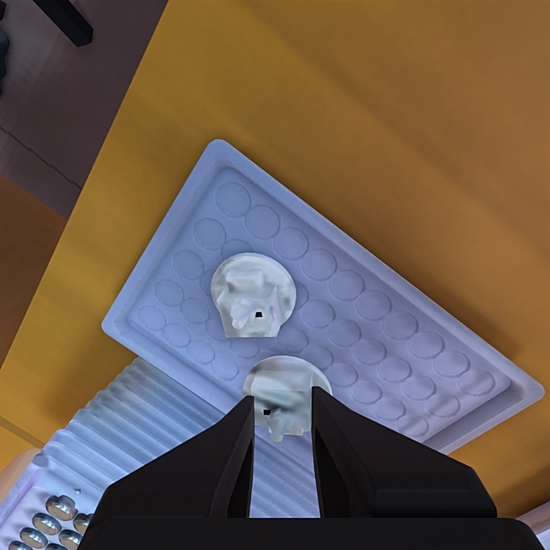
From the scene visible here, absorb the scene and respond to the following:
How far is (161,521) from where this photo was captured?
0.213 ft

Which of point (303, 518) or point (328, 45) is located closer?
point (303, 518)

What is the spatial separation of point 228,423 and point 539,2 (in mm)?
141

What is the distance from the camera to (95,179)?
0.170 m

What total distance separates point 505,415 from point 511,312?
0.038m

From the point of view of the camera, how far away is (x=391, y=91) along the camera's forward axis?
0.133 metres

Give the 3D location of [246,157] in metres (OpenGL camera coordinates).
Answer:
(-0.009, 0.037, -0.133)

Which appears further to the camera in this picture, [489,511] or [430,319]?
[430,319]

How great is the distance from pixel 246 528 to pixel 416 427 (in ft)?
0.433

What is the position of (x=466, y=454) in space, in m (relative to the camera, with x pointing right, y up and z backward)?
(0.089, -0.083, -0.197)

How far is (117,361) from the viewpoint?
0.217 metres

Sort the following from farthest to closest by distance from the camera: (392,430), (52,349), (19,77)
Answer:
(19,77), (52,349), (392,430)

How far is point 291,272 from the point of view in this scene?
154mm

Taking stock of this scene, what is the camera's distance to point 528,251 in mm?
148

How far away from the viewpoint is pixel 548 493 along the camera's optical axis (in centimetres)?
19.8

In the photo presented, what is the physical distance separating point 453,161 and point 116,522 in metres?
0.134

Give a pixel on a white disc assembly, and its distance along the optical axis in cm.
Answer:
[261, 308], 14.7 cm

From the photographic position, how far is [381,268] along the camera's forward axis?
5.51 inches
